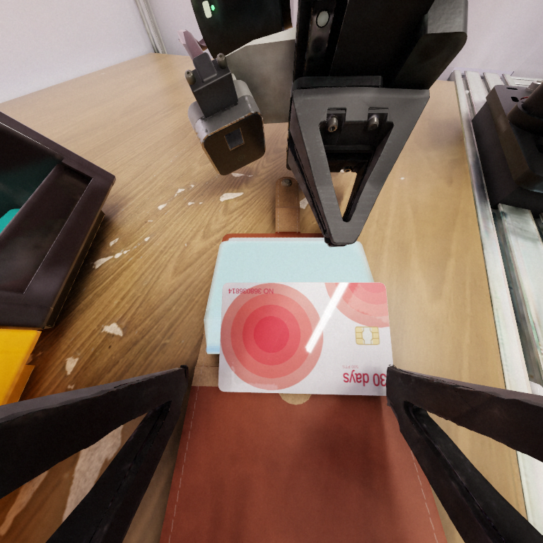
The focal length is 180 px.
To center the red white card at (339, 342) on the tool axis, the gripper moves 0.028 m right and 0.014 m up.
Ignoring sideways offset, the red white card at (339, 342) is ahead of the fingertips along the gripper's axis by 0.010 m.
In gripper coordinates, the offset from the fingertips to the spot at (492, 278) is 0.145 m right, 0.044 m up and 0.043 m forward.
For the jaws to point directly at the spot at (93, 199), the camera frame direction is up.
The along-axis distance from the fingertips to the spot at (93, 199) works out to 0.045 m.
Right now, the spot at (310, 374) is 0.015 m from the gripper tips.
